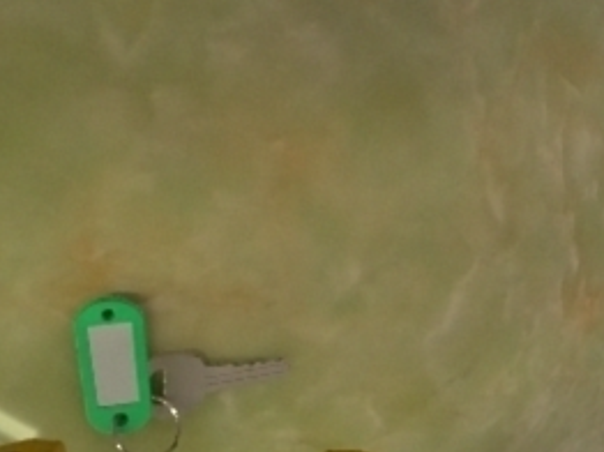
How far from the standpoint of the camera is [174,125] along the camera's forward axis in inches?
6.08

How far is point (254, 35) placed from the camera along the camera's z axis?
15.6 cm

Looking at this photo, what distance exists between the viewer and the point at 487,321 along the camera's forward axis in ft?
0.792

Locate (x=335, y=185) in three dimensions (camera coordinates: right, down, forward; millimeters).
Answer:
(11, -13, 184)

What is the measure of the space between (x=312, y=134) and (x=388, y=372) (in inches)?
4.13

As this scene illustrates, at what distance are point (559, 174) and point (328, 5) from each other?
130 mm

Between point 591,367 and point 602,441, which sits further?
point 602,441

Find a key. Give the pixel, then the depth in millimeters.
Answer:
(185, 374), 179 millimeters

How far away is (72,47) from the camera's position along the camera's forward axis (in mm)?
135

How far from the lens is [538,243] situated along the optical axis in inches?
9.45

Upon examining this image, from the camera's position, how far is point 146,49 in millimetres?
144

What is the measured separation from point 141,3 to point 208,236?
0.234 ft

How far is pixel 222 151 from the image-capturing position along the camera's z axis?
0.163 m

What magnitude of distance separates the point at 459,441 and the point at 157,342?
0.173 meters

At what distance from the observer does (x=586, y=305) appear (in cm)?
27.6

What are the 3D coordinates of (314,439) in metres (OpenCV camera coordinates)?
(0.007, 0.086, 0.219)

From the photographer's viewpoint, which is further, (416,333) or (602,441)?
(602,441)

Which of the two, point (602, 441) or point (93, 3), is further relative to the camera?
point (602, 441)
